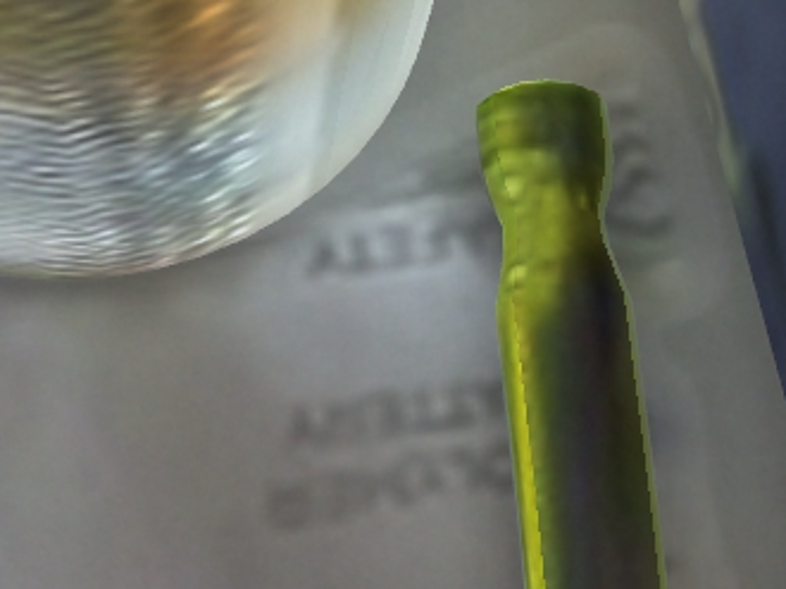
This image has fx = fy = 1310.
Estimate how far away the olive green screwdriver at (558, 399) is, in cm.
11.2
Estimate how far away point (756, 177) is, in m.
0.122
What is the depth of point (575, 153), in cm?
12.1
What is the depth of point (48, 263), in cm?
11.9
